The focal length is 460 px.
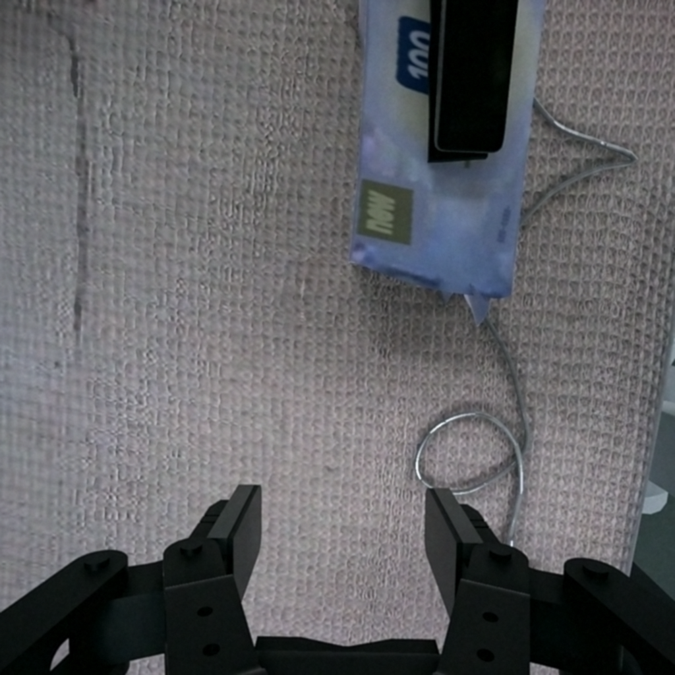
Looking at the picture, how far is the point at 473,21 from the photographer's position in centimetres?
17.1

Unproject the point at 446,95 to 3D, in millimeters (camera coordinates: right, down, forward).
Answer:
(43, -95, 181)

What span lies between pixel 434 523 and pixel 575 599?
0.045 meters

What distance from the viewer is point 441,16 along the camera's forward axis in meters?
0.182

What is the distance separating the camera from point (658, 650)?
76 millimetres

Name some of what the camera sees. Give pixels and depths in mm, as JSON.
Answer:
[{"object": "black stapler", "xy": [473, 132], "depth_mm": 185}, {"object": "cable", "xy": [513, 372], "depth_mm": 327}]

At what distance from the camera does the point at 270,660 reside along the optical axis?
0.074 metres

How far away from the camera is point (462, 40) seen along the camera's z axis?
173mm

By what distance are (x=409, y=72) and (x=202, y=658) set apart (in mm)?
234

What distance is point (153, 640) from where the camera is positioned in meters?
0.097

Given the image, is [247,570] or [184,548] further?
[247,570]

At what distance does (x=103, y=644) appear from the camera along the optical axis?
94 mm

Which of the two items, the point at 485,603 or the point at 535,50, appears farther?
the point at 535,50

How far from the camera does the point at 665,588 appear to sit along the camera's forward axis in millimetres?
1125

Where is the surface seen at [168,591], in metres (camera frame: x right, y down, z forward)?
(-0.030, 0.045, 0.081)

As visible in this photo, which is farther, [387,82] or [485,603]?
[387,82]

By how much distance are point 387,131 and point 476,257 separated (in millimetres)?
73

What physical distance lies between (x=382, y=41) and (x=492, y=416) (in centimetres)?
23.9
